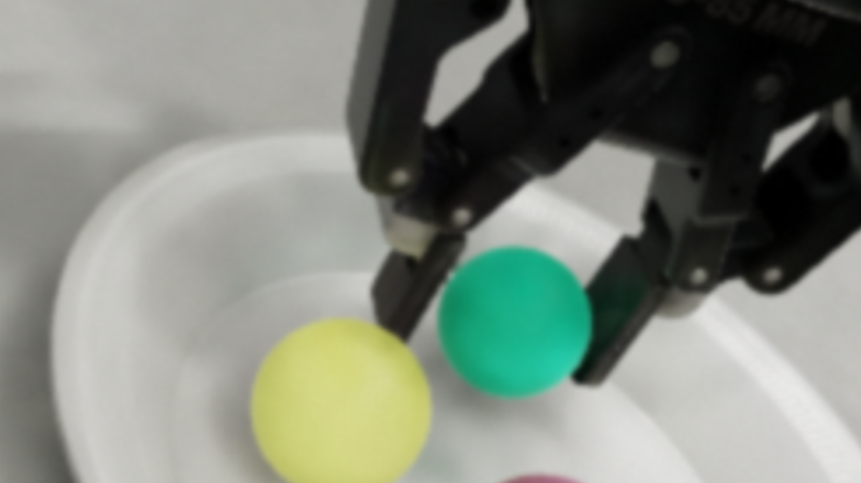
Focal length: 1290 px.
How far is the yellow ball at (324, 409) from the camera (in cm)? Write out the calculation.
True size ≈ 3.8 cm
Opposite edges: (252, 409), (429, 409)
Size in pixels = 429 − 252 = 177 px
Depth = focal length × true size ÷ size in pixels = 1290 × 3.8 ÷ 177 = 27.7 cm
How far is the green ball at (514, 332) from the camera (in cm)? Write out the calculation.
True size ≈ 3.9 cm
Opposite edges: (514, 245), (514, 398)
Size in pixels = 398 − 245 = 153 px
Depth = focal length × true size ÷ size in pixels = 1290 × 3.9 ÷ 153 = 32.9 cm
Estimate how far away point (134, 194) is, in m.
0.305
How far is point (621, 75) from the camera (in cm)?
26.5
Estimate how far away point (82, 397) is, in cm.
25.1
